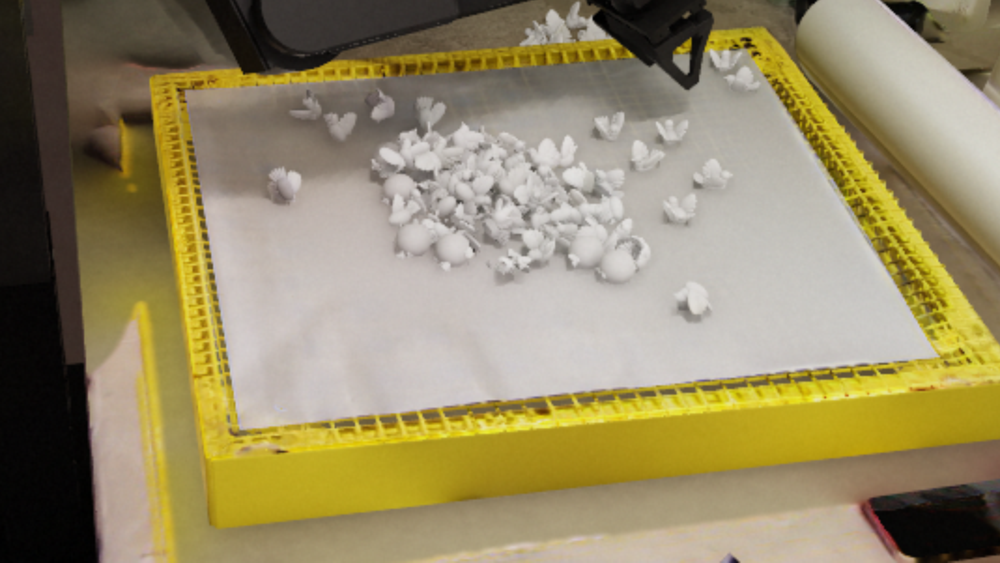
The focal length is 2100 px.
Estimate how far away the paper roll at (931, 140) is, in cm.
184.4
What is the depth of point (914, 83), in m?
1.875
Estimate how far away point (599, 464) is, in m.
1.530
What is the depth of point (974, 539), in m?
1.471
